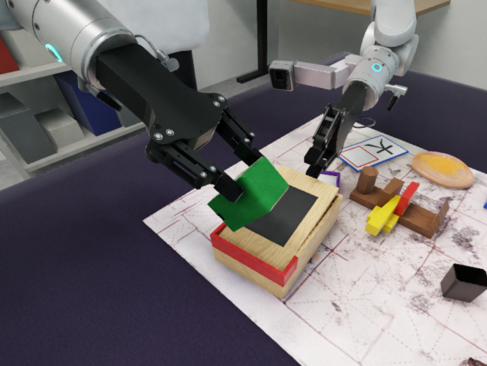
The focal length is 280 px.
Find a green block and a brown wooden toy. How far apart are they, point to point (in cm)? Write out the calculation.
Green block: at (265, 182), depth ≈ 23.8 cm
Brown wooden toy: at (363, 186), depth ≈ 43.7 cm
Offset across the image ≈ 14.7 cm
Depth offset = 43.7 - 23.8 = 19.9 cm
Straight-line distance = √(offset across the image² + depth offset²) = √(14.7² + 19.9²) = 24.7 cm
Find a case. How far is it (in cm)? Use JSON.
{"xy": [243, 258], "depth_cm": 32.3}
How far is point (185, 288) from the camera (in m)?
0.345
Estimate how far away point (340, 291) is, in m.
0.346
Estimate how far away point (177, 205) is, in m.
0.442
